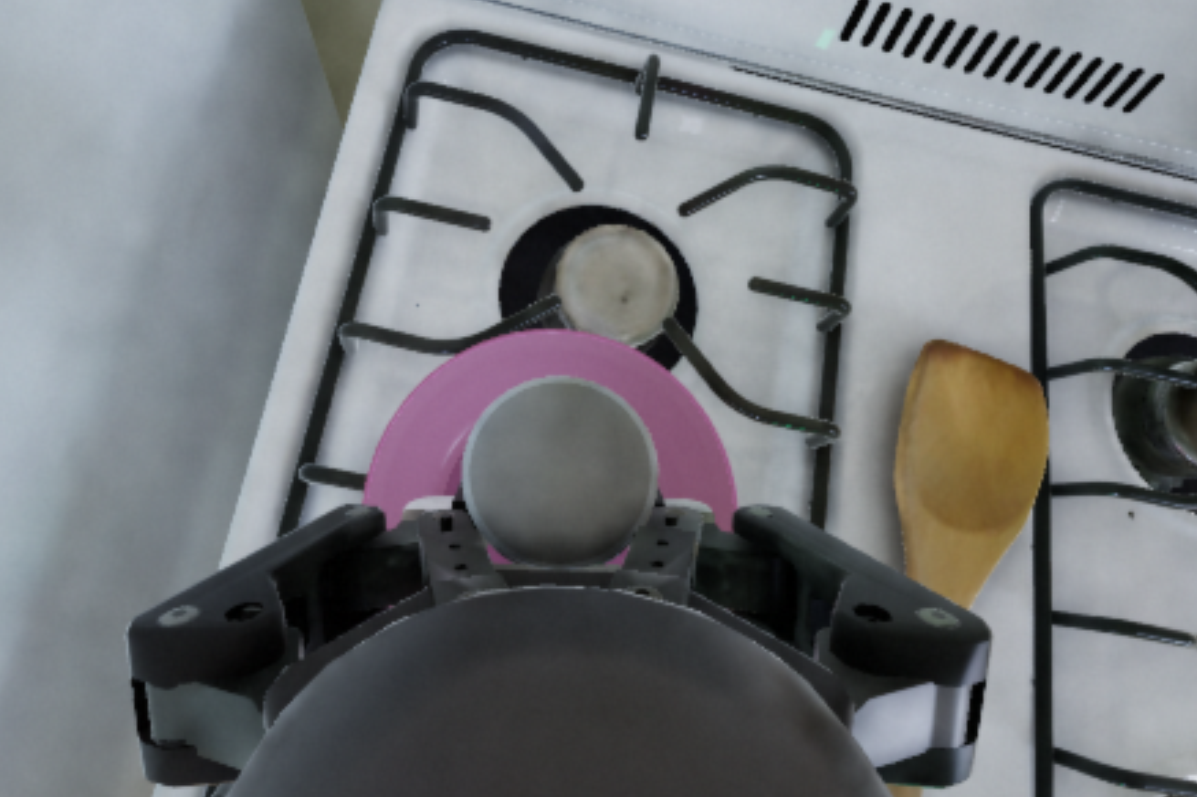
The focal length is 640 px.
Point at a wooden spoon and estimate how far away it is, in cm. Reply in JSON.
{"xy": [938, 477], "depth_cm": 28.2}
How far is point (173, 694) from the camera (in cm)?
10.0
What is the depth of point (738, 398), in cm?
26.6
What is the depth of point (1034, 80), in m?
0.319
